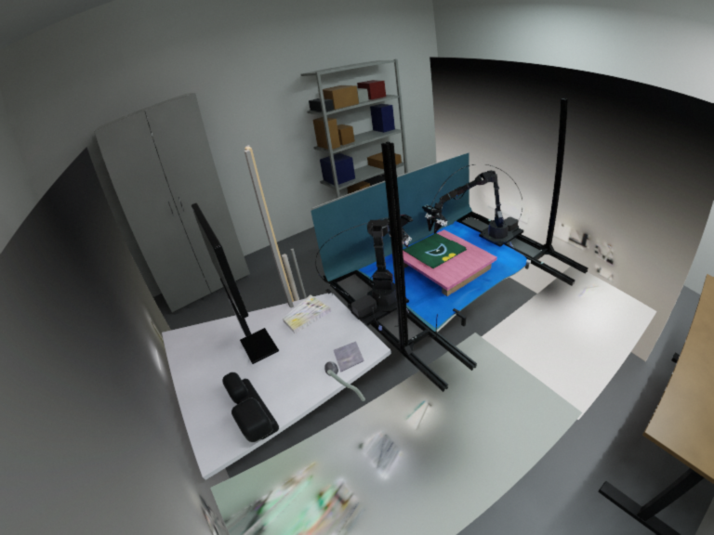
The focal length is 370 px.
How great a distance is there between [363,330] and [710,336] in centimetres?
196.0

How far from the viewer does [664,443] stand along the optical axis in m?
0.992

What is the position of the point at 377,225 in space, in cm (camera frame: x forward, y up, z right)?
(169.9, 19.7, 9.7)

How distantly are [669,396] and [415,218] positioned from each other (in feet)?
6.032

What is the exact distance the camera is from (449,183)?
2.435 m

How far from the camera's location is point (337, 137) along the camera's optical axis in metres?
3.699

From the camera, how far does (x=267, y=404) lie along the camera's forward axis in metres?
1.489

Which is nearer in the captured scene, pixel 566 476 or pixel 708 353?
pixel 708 353

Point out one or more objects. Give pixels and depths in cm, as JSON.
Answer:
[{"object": "board", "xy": [459, 274], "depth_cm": 192.3}]

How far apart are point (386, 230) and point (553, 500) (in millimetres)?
1726

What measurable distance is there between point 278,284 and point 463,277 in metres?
2.085

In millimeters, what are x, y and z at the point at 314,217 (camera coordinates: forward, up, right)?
(1963, 269, -228)

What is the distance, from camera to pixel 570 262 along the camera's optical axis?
1.991 metres

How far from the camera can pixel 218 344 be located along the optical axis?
183.5 centimetres

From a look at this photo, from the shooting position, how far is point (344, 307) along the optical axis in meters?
1.958

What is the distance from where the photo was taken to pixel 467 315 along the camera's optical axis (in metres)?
2.825

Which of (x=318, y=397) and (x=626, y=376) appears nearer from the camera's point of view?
(x=318, y=397)

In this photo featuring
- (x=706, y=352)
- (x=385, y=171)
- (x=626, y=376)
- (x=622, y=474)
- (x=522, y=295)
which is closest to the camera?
(x=385, y=171)
